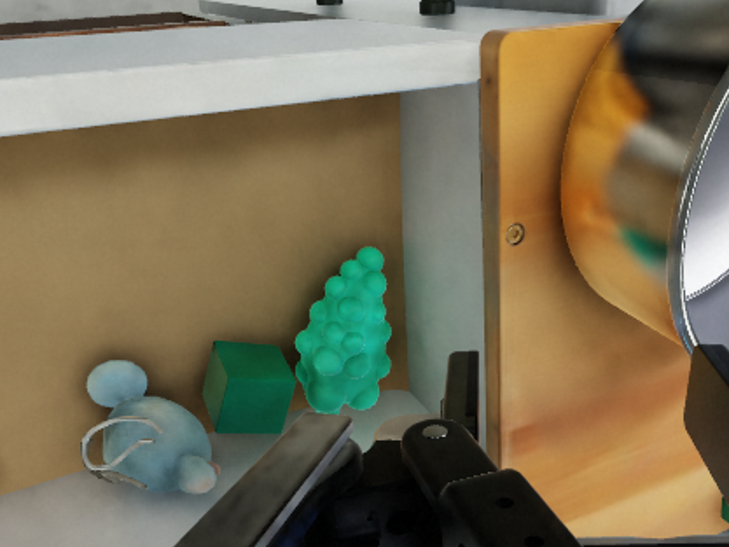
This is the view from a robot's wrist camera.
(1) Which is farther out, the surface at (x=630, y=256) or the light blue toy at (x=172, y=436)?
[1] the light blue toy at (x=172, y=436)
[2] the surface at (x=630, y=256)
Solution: [1] the light blue toy at (x=172, y=436)
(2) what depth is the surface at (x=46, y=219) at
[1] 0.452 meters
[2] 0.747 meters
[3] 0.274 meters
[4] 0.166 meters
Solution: [3] 0.274 meters
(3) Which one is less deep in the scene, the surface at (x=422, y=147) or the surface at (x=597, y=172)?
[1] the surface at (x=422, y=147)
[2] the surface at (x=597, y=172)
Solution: [2] the surface at (x=597, y=172)
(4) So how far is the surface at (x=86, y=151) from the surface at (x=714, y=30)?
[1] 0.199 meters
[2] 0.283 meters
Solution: [1] 0.199 meters
